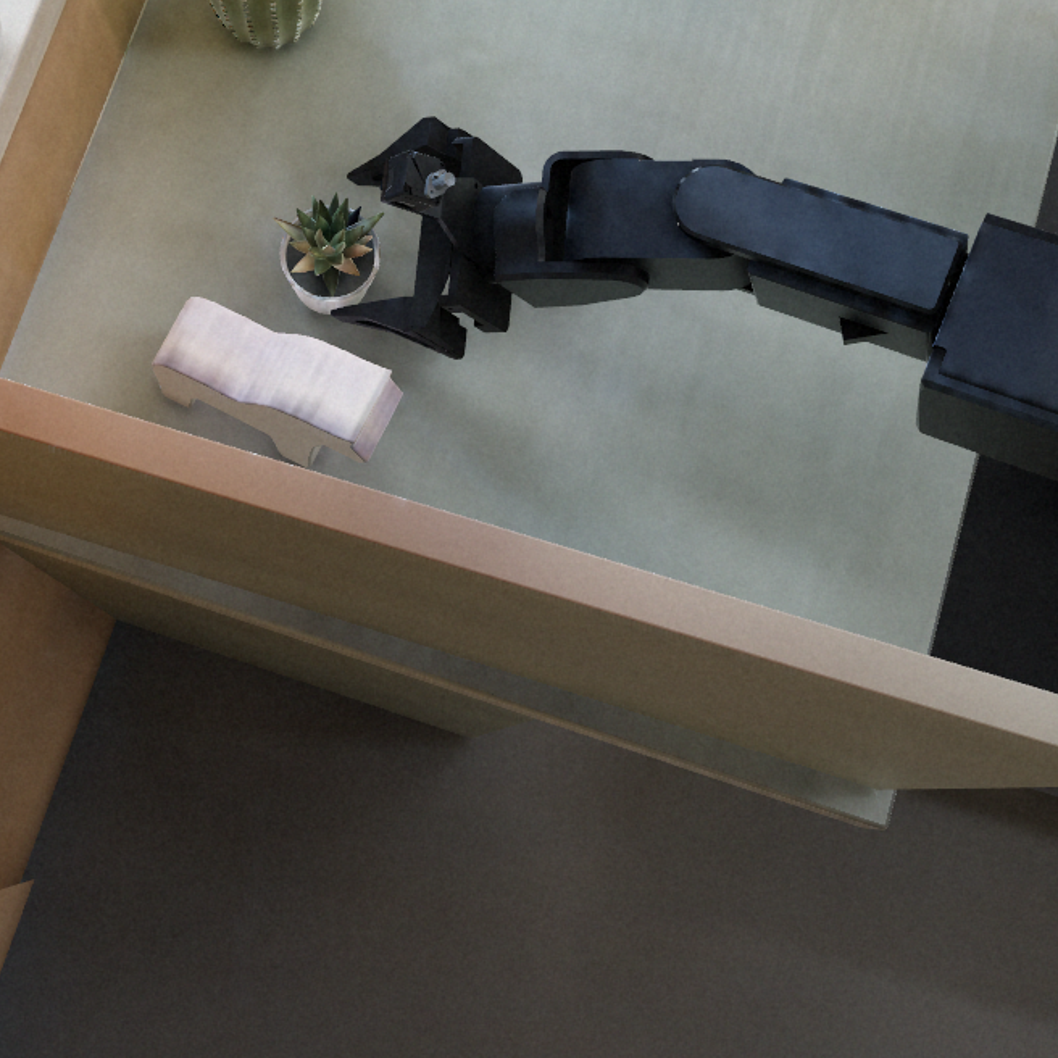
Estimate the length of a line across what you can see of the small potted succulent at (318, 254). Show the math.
True size ≈ 6.0 cm
Endpoints: (280, 261), (378, 244)
Apparent size = √((378 − 280)² + (261 − 244)²) = 99 px
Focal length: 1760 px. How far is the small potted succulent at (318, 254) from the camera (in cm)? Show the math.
Depth = focal length × true size / apparent size = 1760 × 6.0 / 99 = 106.7 cm
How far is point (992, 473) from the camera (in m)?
1.611
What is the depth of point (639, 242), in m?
0.951
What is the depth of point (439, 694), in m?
1.264
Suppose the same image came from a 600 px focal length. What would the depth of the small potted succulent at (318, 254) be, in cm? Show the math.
Depth = focal length × true size / apparent size = 600 × 6.0 / 99 = 36.4 cm
